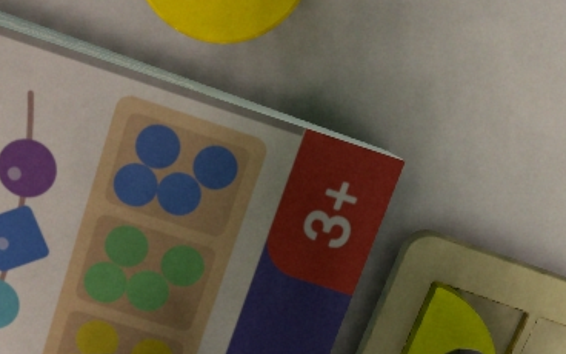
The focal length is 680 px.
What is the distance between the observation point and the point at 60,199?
14.0 centimetres

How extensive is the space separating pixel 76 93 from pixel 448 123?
0.295ft

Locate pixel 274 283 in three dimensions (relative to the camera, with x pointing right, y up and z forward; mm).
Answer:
(-2, -23, 145)

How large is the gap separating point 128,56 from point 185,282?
59 millimetres

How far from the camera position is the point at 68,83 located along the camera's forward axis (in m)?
0.134

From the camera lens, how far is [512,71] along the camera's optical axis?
0.168 meters

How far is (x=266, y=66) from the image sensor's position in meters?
0.167

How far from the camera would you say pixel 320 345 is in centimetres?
14.9

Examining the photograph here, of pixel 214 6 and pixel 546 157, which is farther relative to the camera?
pixel 546 157

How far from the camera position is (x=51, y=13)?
0.163 m

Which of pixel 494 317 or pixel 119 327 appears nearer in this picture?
pixel 119 327

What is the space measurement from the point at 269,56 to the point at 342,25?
1.9cm

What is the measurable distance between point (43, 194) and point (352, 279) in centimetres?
6.7

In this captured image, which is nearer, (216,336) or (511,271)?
(216,336)

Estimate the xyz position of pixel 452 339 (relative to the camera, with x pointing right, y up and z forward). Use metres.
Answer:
(0.043, -0.041, 0.174)

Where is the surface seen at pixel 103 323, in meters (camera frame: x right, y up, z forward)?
(-0.038, -0.031, 0.146)

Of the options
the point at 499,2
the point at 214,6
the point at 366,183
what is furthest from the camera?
the point at 499,2

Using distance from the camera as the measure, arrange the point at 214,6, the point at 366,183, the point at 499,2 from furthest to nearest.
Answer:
1. the point at 499,2
2. the point at 366,183
3. the point at 214,6

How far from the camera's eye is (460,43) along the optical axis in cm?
16.6

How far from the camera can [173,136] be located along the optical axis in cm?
13.7

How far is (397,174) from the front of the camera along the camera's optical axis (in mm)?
140
